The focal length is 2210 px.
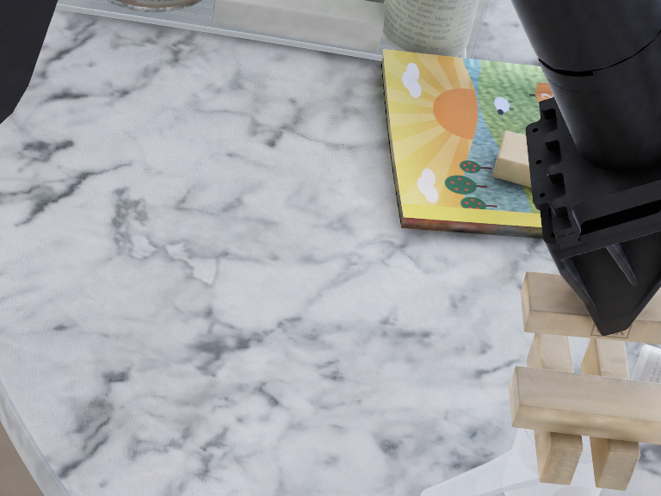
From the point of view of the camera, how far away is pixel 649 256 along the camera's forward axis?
0.927m

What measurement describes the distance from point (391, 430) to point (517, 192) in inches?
7.40

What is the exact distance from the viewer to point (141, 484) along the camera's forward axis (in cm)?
99.2

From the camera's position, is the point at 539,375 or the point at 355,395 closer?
the point at 539,375

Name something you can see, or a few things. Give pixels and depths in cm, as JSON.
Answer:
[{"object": "wooden block", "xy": [528, 397], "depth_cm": 95.0}]

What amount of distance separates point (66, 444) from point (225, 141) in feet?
0.771

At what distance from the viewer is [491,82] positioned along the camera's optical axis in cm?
123.2

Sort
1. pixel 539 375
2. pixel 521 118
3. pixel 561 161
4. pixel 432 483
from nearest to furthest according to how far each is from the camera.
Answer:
pixel 561 161, pixel 539 375, pixel 432 483, pixel 521 118

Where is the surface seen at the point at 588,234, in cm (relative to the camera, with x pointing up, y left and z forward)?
(0.5, -10.4, 89.2)

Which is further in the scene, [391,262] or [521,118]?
[521,118]

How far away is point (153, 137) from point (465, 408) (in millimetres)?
233

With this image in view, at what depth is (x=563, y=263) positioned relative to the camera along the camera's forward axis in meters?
0.905

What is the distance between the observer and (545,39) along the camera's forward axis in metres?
0.841

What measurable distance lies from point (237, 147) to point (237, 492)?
239mm

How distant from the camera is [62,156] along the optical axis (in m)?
1.144

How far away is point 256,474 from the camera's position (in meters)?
1.009

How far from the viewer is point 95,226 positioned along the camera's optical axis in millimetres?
1110

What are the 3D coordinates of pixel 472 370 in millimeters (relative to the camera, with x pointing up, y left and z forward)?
(-60, -70, 1082)
